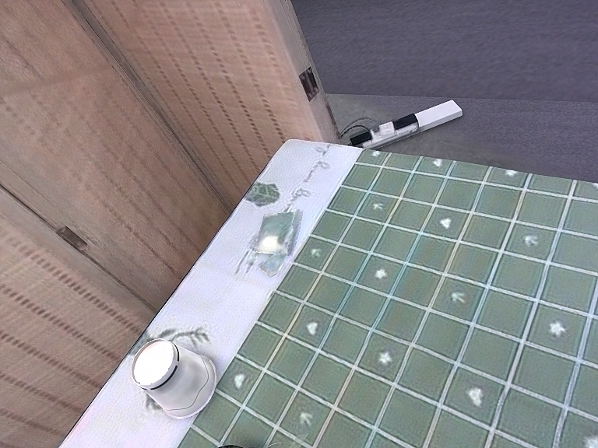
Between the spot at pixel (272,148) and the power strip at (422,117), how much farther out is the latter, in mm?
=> ~828 mm
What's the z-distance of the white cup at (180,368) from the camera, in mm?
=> ~491 mm
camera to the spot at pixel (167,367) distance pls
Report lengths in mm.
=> ~485 mm
